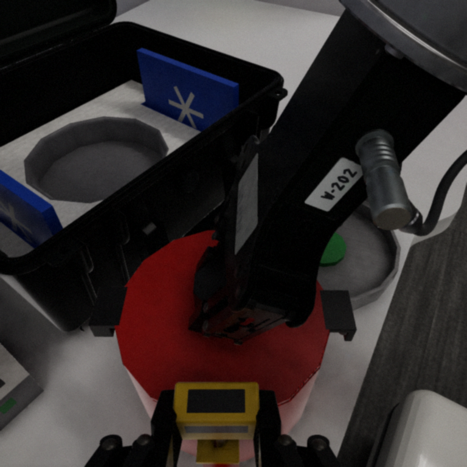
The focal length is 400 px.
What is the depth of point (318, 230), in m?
0.140
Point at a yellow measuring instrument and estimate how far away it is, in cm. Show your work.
Pixel: (217, 415)
Endpoints: (177, 414), (256, 414)
Apparent span = 256 − 177 = 79 px
Real span ≈ 2.7 cm
Distance = focal length × real span / apparent span = 400 × 2.7 / 79 = 13.7 cm
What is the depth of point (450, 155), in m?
0.440
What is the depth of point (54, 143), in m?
0.397
